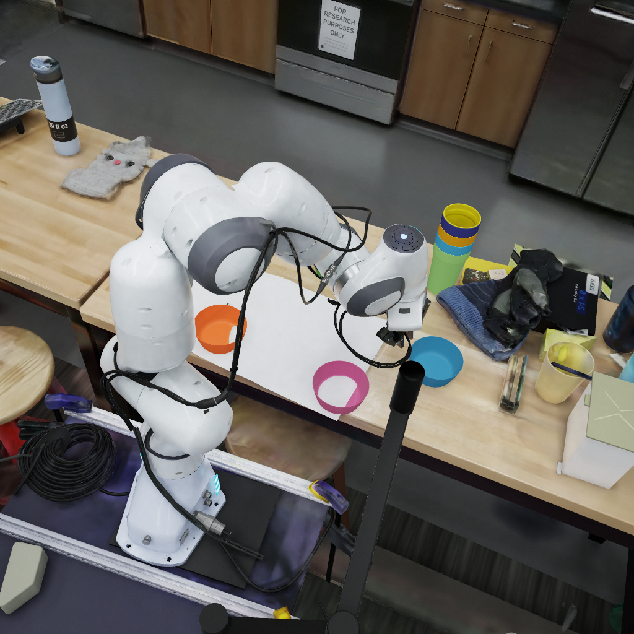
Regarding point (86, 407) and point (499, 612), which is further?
point (499, 612)

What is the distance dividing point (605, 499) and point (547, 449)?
14.2 cm

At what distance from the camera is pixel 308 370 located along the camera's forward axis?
144.1 cm

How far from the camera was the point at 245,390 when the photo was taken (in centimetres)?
151.2

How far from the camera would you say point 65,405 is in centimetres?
134.8

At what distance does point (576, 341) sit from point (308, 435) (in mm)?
700

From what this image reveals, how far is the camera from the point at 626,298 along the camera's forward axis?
57.59 inches

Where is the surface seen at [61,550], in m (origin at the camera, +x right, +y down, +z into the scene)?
(-0.460, 0.421, 1.181)

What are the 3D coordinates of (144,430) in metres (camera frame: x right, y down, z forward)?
(-0.292, 0.192, 1.111)

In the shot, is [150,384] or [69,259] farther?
[69,259]

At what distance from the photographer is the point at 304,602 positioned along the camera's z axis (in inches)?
82.98

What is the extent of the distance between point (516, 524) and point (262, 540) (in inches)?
55.19

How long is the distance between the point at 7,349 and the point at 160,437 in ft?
3.279

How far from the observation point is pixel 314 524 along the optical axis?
1276 mm

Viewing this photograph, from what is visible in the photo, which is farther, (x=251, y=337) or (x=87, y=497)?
(x=251, y=337)

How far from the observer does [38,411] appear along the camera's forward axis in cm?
247.2

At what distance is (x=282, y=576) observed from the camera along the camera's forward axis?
120.4 centimetres
